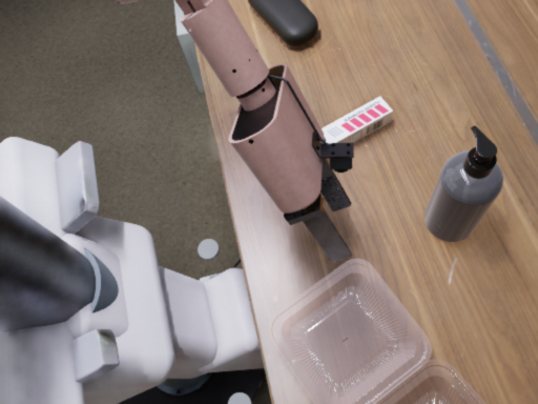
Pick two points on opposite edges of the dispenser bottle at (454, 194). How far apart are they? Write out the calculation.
Real span ≈ 6.6 cm
Endpoints: (435, 186), (488, 209)
Apparent span = √((488 − 435)² + (209 − 186)²) = 58 px
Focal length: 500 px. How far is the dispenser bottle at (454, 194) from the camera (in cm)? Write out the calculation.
Depth = focal length × real span / apparent span = 500 × 6.6 / 58 = 56.9 cm
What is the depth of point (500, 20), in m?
0.837
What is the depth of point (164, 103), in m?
1.950
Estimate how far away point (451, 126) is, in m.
0.764
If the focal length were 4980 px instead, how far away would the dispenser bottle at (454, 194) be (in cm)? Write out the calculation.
Depth = focal length × real span / apparent span = 4980 × 6.6 / 58 = 566.7 cm
